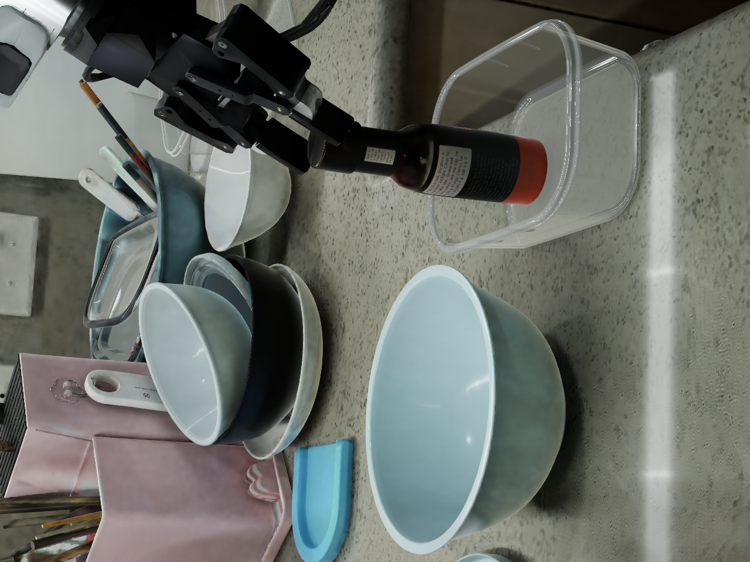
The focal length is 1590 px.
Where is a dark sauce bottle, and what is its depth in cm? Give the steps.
Pixel: (413, 146)
Edge pixels: (447, 197), (456, 126)
Span in the image = √((456 − 447)² + (197 − 126)²) = 72 px
Real span ≈ 4.7 cm
Distance = focal length × real span ÷ span in the image = 1590 × 4.7 ÷ 72 = 103.8 cm
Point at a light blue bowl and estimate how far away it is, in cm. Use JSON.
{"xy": [173, 335], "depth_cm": 145.8}
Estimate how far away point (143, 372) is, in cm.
151.5
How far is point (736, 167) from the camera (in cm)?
87.8
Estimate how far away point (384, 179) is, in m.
1.326
